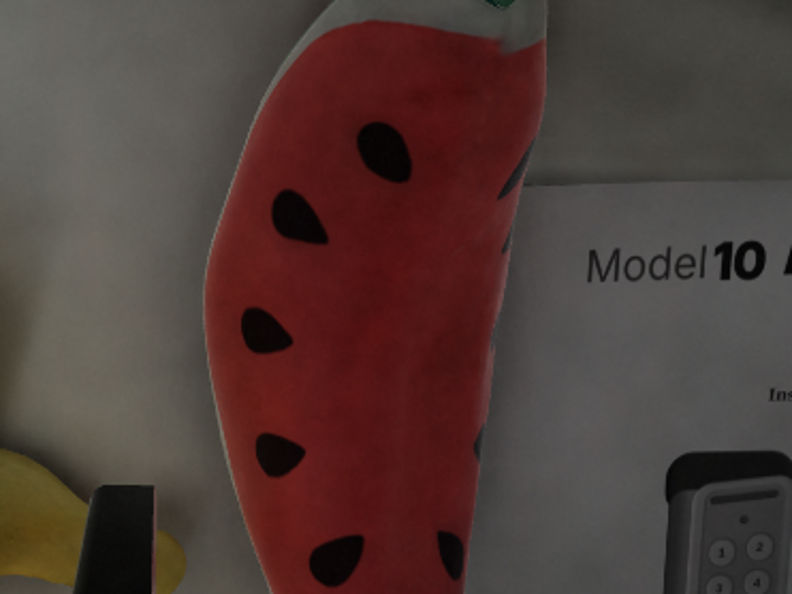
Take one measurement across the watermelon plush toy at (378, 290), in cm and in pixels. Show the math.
Real size ≈ 5.1 cm
Edges: (207, 263), (501, 311)
Size in the image = √((501 − 207)² + (311 − 263)²) = 298 px
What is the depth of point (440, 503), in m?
0.256
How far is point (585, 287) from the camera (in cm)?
28.8
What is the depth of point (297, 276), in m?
0.240
